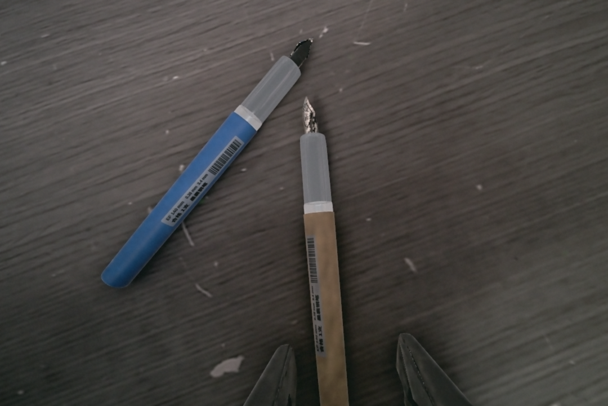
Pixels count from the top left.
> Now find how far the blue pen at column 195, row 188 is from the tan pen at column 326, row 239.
2.1 inches
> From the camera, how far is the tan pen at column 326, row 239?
3.7 inches
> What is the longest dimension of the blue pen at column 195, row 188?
4.9 inches
